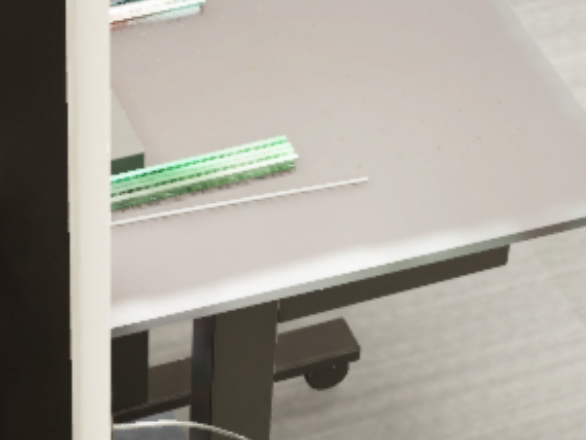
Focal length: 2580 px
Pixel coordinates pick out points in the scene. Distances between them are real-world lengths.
<question>Based on this photo, what's the distance between pixel [340, 107] and pixel [418, 354]?</question>
<answer>Somewhere around 0.95 m.</answer>
<question>Quick one: depth of pixel [340, 107]?</question>
<answer>About 2.99 m from the camera.</answer>
<question>Can you tell how far pixel [521, 251] is from the camera?</question>
<answer>Maybe 4.04 m.</answer>
<question>What's the depth of pixel [418, 354] in this frame?</question>
<answer>Depth: 3.87 m.</answer>
<question>Can you tell how far pixel [120, 354] is from the camera?</question>
<answer>The depth is 3.54 m.</answer>
